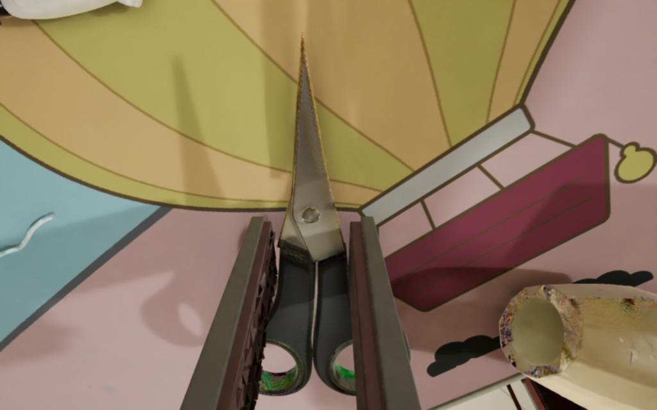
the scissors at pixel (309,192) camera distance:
92 millimeters
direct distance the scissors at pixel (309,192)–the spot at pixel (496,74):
65 millimeters
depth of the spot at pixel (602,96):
108 millimeters
